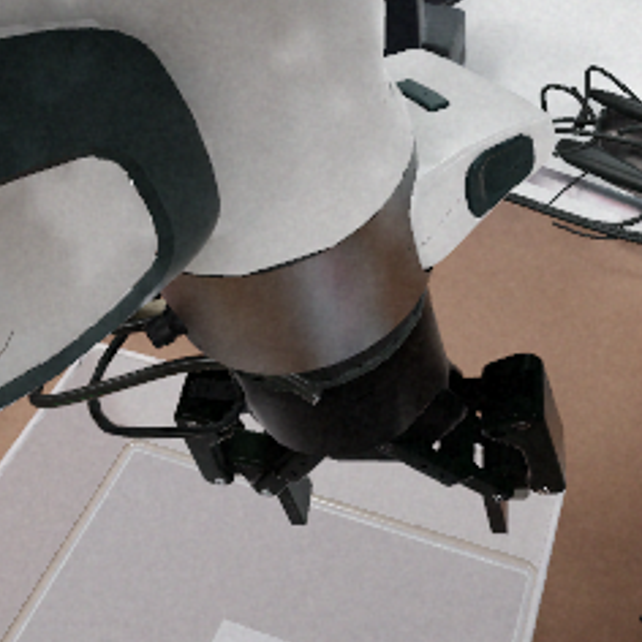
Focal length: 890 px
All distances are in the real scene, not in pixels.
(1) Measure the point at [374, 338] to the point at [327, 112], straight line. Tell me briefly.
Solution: About 8.0 cm.
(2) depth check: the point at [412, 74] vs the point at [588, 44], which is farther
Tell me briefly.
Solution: That would be the point at [588, 44].
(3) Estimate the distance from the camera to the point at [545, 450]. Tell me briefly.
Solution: Looks like 33.6 cm.
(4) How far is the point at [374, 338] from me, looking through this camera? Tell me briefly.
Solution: Roughly 25.9 cm from the viewpoint.
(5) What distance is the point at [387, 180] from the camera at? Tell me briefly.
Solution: Looks like 22.7 cm.
